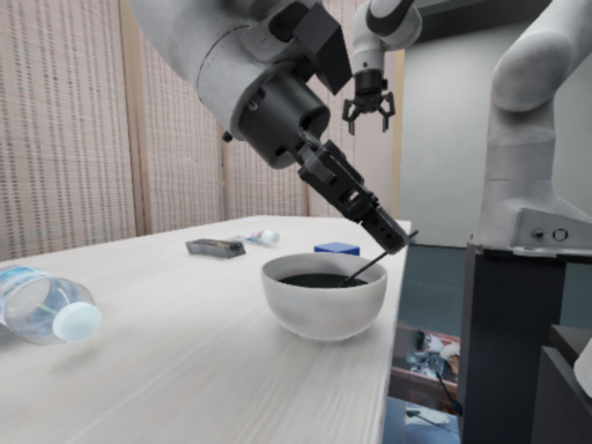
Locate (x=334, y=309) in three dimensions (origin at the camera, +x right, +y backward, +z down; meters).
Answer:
(0.029, -0.207, 0.066)

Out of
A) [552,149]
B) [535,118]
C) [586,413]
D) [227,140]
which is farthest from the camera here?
[535,118]

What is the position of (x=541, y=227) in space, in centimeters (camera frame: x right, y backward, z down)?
(46.0, -51.4, 1.0)

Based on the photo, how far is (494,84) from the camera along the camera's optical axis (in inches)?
20.39

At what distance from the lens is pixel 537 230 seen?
0.515 meters

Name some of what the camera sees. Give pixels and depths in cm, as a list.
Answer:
- black box [195,246]: 55.5 cm
- clear bottle [28,304]: 22.1 cm
- bowl [325,312]: 20.8 cm

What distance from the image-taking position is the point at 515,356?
55.0 centimetres

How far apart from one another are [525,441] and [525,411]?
0.217 ft

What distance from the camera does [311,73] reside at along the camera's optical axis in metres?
0.248

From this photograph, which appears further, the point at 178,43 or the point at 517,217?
the point at 517,217

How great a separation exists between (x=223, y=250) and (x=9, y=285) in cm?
29.6

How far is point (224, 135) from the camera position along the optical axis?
0.884 feet

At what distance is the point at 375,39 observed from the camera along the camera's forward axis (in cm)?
73.7

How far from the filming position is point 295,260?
1.026 feet

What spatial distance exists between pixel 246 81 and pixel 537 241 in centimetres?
59.8

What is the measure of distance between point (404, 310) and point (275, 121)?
1.932 meters

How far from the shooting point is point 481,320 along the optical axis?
0.568m

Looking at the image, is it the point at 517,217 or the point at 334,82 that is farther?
the point at 517,217
